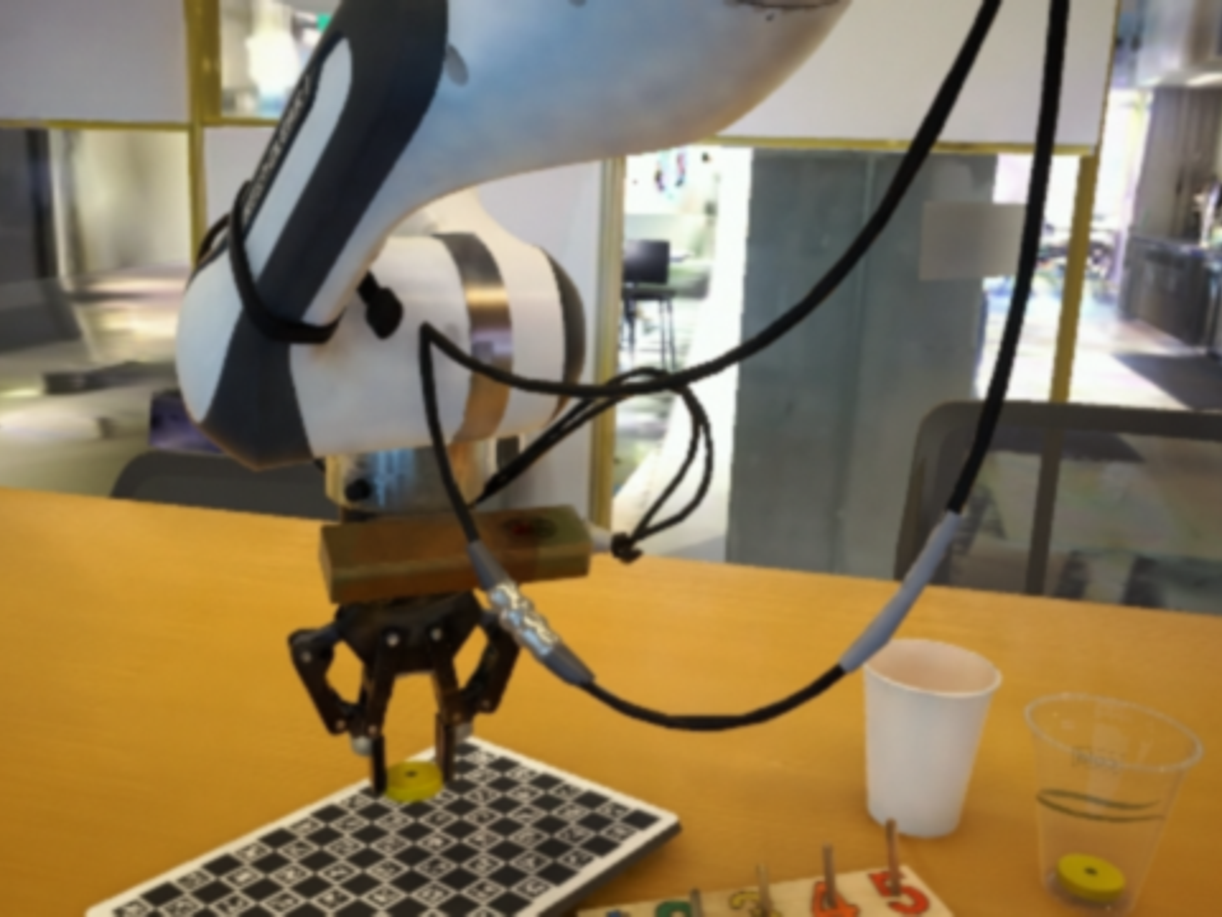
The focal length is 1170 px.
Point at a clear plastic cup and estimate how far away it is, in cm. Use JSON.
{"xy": [1101, 839], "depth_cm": 67.0}
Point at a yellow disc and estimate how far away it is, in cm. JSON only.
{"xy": [400, 778], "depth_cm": 69.8}
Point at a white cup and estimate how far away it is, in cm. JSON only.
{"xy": [925, 750], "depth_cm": 74.7}
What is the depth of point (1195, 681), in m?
1.022
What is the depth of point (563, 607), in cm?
115.1
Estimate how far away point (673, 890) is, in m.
0.705
